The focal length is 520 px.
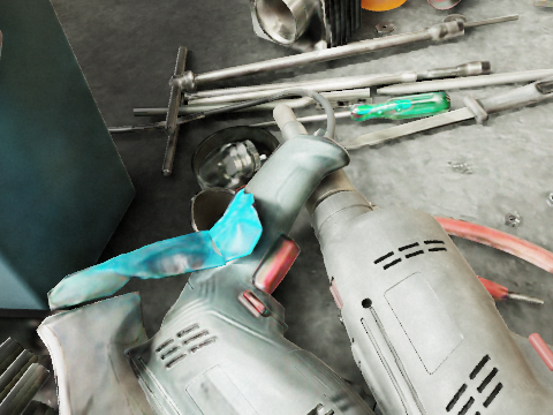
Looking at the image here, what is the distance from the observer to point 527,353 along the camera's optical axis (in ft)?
0.873

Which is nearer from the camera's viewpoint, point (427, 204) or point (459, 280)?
point (459, 280)

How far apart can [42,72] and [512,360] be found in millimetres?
301

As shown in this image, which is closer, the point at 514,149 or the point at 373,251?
the point at 373,251

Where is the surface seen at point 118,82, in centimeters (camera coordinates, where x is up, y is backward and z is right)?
(13.2, -55.4, -16.7)

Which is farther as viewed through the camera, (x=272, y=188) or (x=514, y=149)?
(x=514, y=149)

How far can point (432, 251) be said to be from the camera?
0.297m

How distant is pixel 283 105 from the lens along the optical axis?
0.439 meters

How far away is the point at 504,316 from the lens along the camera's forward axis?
33.6 cm

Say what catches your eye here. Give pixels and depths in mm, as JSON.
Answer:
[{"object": "green handled screwdriver", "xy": [370, 111], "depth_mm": 457}, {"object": "red handled pliers", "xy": [506, 240], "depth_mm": 355}]

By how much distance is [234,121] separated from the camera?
0.491 metres

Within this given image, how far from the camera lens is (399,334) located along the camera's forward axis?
279 mm

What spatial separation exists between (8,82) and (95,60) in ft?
1.055

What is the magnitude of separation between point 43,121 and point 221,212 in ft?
0.491

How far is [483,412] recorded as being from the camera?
0.243 m

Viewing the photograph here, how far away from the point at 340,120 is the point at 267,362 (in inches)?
10.56

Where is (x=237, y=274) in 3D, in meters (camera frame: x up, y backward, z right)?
(-0.040, -0.315, -0.023)

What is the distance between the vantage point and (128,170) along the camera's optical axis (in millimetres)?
466
